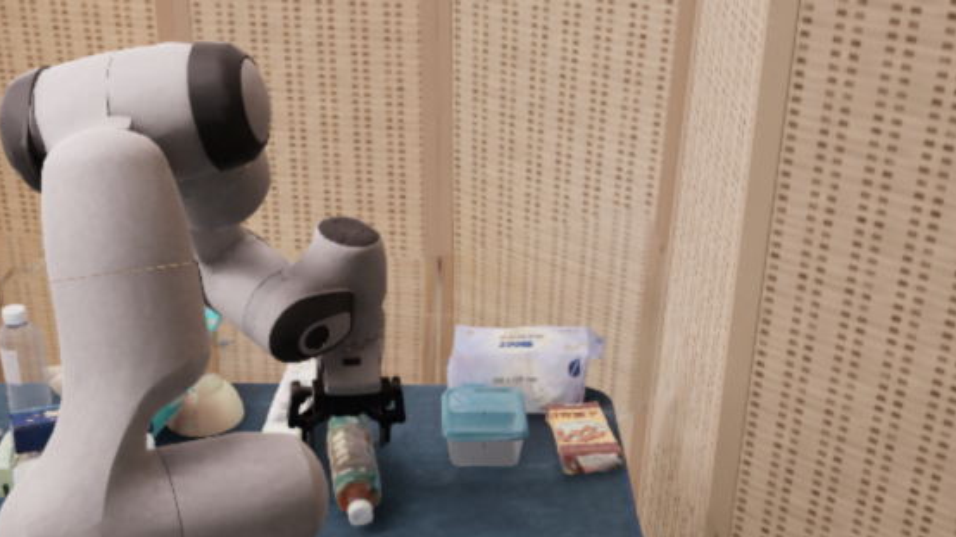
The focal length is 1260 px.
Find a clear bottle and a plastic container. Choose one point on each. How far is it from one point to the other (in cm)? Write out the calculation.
Clear bottle: at (25, 337), depth ≈ 173.2 cm
Plastic container: at (478, 458), depth ≈ 171.6 cm
Gap in the image plane ≈ 64.7 cm
Depth gap = 173.2 - 171.6 = 1.6 cm
Distance = √(gap in the image plane² + depth gap²) = √(64.7² + 1.6²) = 64.7 cm
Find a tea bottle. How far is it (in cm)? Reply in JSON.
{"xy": [358, 465], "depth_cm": 161.7}
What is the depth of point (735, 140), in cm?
160.3
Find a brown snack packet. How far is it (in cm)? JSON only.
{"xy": [584, 435], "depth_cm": 175.6}
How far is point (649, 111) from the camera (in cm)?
202.1
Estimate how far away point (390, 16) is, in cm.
224.1
